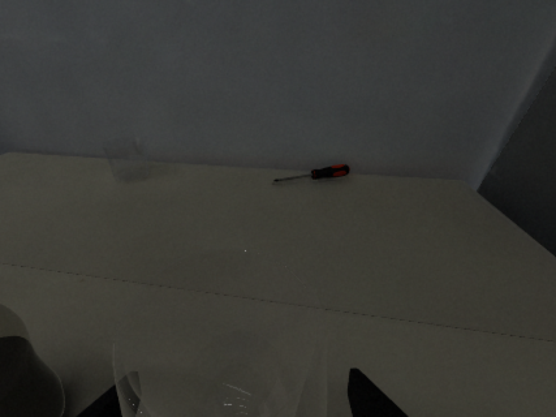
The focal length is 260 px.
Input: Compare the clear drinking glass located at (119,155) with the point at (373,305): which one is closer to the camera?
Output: the point at (373,305)
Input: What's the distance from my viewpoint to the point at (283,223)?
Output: ~0.428 m
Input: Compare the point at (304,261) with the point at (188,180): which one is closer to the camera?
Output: the point at (304,261)
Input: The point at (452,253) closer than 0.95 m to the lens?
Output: yes
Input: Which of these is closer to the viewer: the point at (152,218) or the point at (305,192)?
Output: the point at (152,218)
